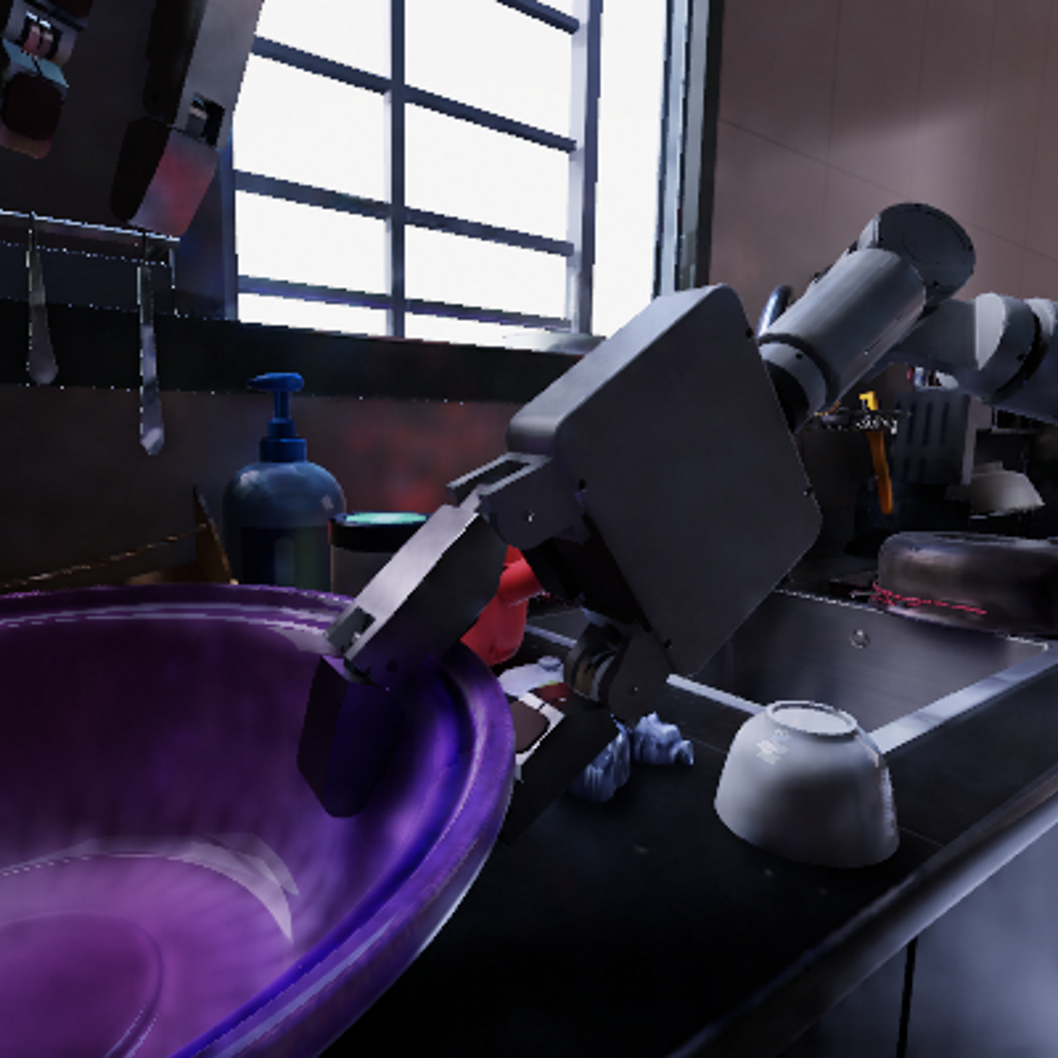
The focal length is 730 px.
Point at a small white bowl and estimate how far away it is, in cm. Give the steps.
Position in the image: (789, 784)
Endpoints: (796, 862), (835, 709)
Span in pixels = √((835 − 796)² + (862 − 709)²) = 158 px
True span ≈ 9.2 cm
Distance from the camera = focal length × true span / span in pixels = 730 × 9.2 / 158 = 42.5 cm
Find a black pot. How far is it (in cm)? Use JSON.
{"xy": [1011, 575], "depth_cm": 81.7}
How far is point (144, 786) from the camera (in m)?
0.36
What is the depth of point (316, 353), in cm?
74.4
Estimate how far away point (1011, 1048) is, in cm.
52.5
